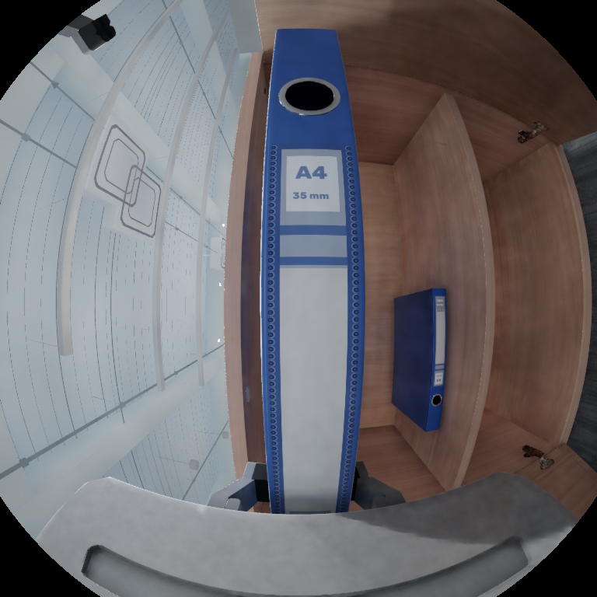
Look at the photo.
Depth order question: does the spot at 337,32 come after the blue folder at 425,371 going away from the camera? (yes/no)
No

How far away from the viewer does the spot at 450,396 sit? Roughly is fine. Use a full sentence.
Along the camera's viewing axis, the spot at 450,396 is 42 cm out.

Say whether the spot at 255,114 sits closer to the lens than the spot at 402,197 does. (yes/no)
Yes

Compare the depth of the spot at 538,324 and the spot at 286,553; which is closer to the camera? Use a full sentence.
Between the spot at 286,553 and the spot at 538,324, the nearer to the camera turns out to be the spot at 286,553.

What is the distance between the blue folder at 425,371 and the spot at 337,32, measured point to point? Roughly is fine. Use a full sentence.
Between the blue folder at 425,371 and the spot at 337,32, the distance is 68 cm.

Kindly provide the distance between the spot at 255,114 and the spot at 450,396. Roughly is fine. Use a full sentence.
Between the spot at 255,114 and the spot at 450,396, the distance is 64 cm.

What distance separates the spot at 402,197 from the spot at 286,553? Roughly is fine. Use a full sentence.
The direct distance between the spot at 402,197 and the spot at 286,553 works out to 80 cm.

If I drew a straight line from the spot at 521,215 to the spot at 538,324, how long would it be? Roughly is fine. Use a full sentence.
In the real scene, the spot at 521,215 and the spot at 538,324 are separated by 35 cm, point to point.

